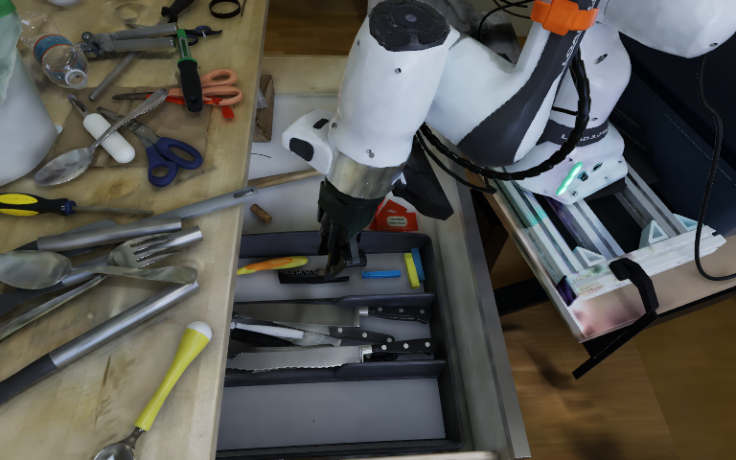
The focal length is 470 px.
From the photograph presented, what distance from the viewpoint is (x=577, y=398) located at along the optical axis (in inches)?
55.09

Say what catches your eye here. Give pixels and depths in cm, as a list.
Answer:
- kitchen utensil [139, 228]: 57.0 cm
- metal utensil [39, 271]: 51.5 cm
- metal kitchen gadget [133, 40]: 76.4 cm
- knife [286, 358]: 67.0 cm
- black handled utensil [255, 339]: 70.3 cm
- scooper [185, 353]: 48.8 cm

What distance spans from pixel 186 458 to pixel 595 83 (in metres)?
0.674

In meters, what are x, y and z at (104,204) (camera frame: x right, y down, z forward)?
(-0.347, -0.034, 0.619)

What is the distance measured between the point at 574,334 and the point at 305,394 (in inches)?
16.71

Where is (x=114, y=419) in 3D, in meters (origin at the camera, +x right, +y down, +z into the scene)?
(-0.255, 0.190, 0.471)

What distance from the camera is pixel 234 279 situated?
0.581 metres

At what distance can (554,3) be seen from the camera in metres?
0.374

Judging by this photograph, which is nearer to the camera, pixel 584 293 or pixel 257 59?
pixel 584 293

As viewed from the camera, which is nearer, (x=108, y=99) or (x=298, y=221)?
(x=108, y=99)

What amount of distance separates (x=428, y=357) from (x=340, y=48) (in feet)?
6.391

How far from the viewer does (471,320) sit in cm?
65.0

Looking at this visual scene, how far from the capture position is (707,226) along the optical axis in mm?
791

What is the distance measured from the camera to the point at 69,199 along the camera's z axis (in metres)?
0.621

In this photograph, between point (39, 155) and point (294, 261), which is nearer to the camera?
point (39, 155)

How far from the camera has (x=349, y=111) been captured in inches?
16.71

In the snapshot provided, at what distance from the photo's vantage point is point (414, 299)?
73.9 centimetres

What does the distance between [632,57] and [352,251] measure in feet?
2.120
